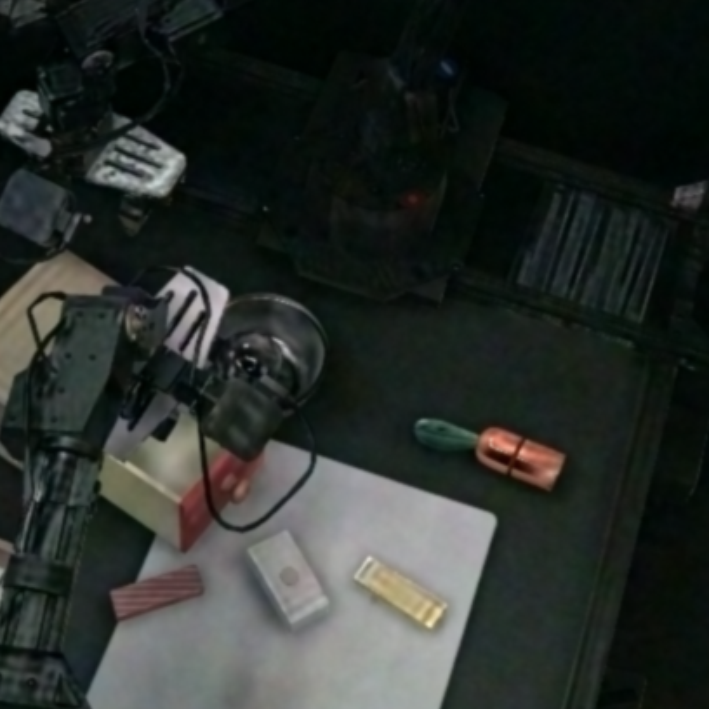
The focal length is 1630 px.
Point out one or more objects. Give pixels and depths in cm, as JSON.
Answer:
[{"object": "orange toy carrot", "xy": [499, 450], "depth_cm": 144.9}, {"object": "pale yellow block", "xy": [374, 577], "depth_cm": 139.0}]

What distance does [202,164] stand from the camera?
1628 mm

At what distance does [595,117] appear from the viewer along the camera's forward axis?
161.0 cm

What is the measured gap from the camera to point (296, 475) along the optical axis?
4.747 feet

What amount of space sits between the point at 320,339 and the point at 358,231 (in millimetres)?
115

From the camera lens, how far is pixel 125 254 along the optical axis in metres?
1.56

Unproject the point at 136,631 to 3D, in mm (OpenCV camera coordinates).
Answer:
(-180, 229, 1358)

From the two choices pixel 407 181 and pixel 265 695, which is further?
pixel 407 181

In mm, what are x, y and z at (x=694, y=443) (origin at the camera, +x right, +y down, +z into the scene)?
(351, 93, 1685)

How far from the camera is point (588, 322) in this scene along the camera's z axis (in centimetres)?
154.7

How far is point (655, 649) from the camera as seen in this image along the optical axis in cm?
187.7

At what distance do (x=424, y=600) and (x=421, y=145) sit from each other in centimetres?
39.6

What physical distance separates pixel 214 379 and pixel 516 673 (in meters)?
0.39

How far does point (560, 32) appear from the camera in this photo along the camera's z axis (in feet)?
5.06

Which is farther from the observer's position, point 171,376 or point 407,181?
point 407,181

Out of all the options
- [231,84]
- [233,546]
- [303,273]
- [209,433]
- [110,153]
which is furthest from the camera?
[231,84]

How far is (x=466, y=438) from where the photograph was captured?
1455mm

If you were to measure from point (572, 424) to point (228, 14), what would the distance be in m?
0.54
